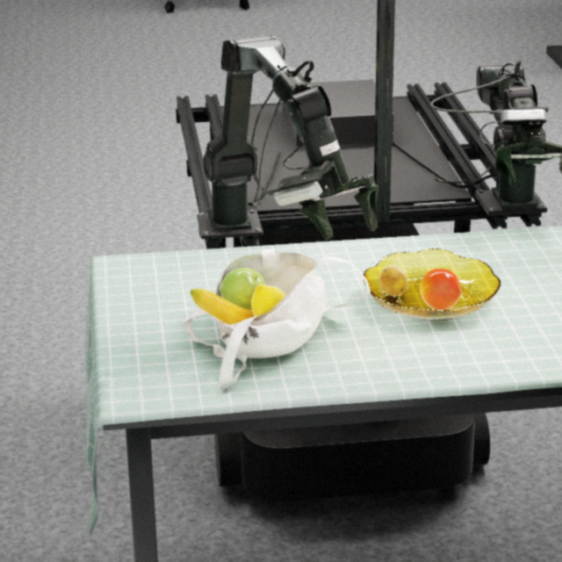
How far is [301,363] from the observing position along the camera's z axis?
2489 mm

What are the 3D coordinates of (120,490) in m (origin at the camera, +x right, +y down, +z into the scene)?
(-0.378, 0.495, 3.477)

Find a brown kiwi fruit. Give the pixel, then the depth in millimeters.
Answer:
(392, 278), 2674 millimeters

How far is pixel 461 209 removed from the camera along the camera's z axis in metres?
3.14

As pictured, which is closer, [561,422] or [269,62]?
[269,62]

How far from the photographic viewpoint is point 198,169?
328.1 cm

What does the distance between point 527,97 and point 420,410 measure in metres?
0.81

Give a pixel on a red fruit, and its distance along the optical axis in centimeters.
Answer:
(446, 287), 260.2 centimeters

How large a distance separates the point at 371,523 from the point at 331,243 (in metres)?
0.76

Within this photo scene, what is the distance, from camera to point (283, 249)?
289.8cm

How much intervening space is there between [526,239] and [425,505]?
0.79 meters

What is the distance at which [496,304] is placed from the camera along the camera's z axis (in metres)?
2.68

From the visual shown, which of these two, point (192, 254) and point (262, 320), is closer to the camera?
point (262, 320)

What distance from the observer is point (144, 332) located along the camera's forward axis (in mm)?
2594

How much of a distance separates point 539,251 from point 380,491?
0.77 m

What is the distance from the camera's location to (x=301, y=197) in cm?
248.2

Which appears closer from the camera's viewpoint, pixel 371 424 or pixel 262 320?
pixel 262 320

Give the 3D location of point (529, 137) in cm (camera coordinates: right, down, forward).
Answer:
(48.3, -28.0, 286.7)

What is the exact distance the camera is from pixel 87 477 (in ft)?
11.58
